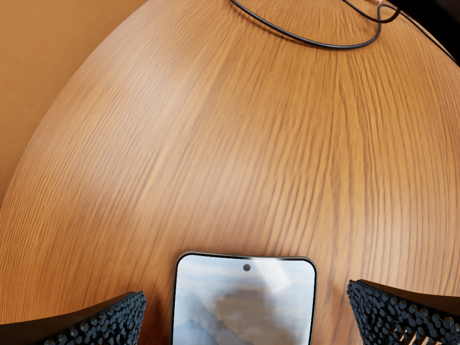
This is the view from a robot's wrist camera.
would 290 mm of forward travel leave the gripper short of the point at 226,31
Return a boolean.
false
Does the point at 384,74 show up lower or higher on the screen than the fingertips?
higher
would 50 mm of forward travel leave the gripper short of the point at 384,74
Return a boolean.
true
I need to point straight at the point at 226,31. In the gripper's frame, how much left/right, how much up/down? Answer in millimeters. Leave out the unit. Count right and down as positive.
[-14, -176]
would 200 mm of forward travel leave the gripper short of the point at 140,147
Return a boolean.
false
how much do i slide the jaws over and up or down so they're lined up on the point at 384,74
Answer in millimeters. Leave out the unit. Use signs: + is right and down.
[+140, -136]
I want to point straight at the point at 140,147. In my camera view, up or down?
up
